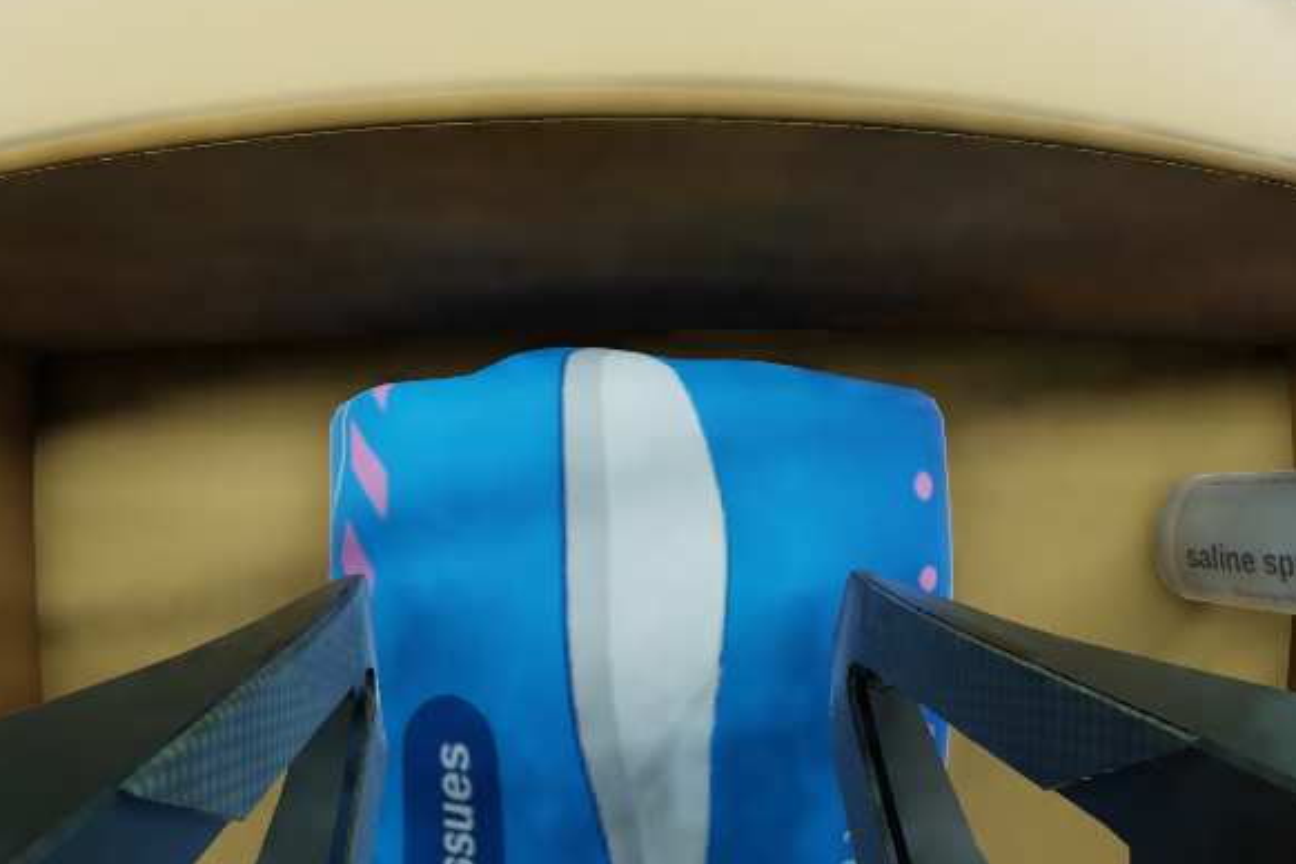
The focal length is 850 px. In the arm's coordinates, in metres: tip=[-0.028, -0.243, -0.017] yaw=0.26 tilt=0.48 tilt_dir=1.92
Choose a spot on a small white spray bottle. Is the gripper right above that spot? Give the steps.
Small white spray bottle: at (1279, 537)
Where the gripper would land: (601, 608)
Offset right in the image ≈ 0.123 m
Offset up in the image ≈ 0.007 m
Image right, in the arm's axes = (cos(yaw), sin(yaw)) = (cos(0.26), sin(0.26)) = (0.966, 0.257)
Image up, in the arm's axes = (-sin(yaw), cos(yaw)) = (-0.257, 0.966)
Move = offset right × image right + offset up × image up = 0.123 × (0.966, 0.257) + 0.007 × (-0.257, 0.966) = (0.117, 0.038) m
Target = tip + move = (-0.028, -0.243) + (0.117, 0.038) = (0.089, -0.205) m
Distance to move = √(0.117² + 0.038²) = 0.123 m
Lined up (within 0.02 m)? 0.123 ≥ 0.02, so no
